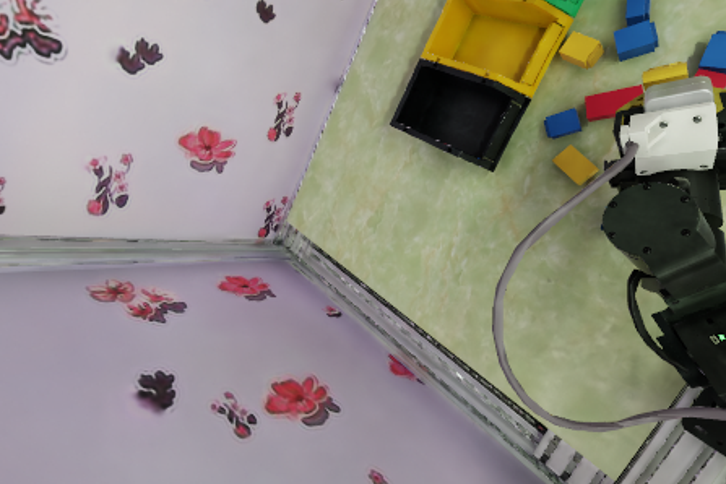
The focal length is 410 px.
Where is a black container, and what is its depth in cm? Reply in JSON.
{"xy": [434, 99], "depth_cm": 73.8}
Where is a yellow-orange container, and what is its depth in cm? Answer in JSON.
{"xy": [492, 51], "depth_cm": 67.9}
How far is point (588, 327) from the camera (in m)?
0.561
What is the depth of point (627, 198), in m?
0.309
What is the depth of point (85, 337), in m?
0.528
